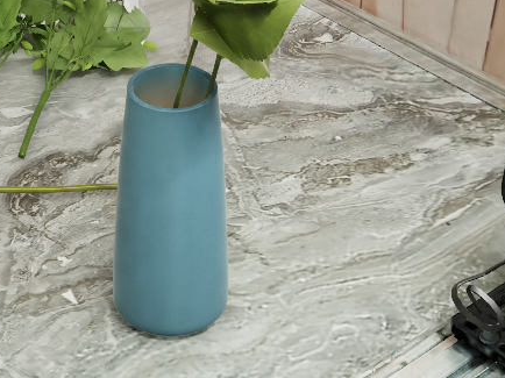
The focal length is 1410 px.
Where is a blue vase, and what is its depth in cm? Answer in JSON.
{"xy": [151, 209], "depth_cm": 107.9}
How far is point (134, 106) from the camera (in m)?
1.05
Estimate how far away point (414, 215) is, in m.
1.29
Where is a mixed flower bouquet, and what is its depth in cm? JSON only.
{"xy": [93, 30], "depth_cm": 144.4}
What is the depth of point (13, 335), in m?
1.15
